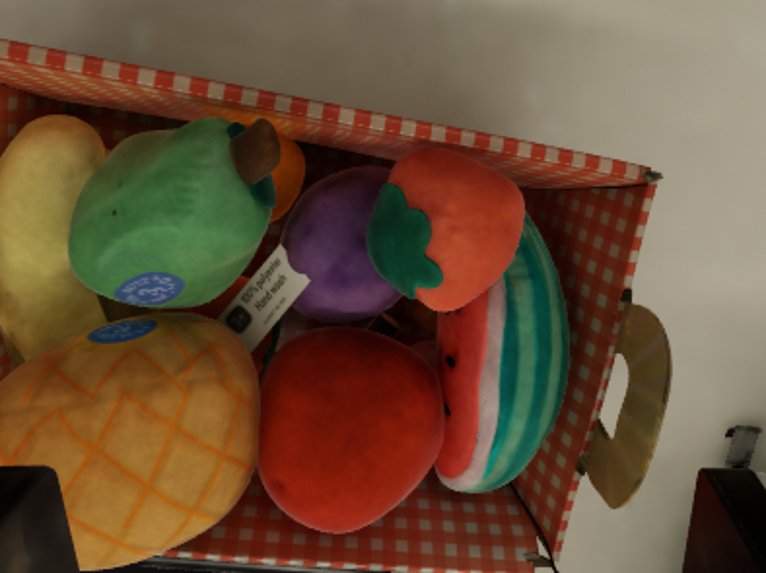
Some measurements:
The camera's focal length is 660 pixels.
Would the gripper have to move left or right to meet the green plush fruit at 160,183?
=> left
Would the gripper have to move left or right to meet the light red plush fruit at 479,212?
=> right
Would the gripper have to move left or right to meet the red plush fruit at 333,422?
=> left
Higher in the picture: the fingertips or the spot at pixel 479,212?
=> the spot at pixel 479,212
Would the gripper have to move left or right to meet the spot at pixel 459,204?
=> right
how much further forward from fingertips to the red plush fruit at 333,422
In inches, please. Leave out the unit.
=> 4.4
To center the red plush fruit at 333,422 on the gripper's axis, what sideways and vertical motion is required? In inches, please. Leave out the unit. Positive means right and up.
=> [-1.1, -2.9]
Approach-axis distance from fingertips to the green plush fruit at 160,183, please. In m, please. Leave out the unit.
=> 0.109
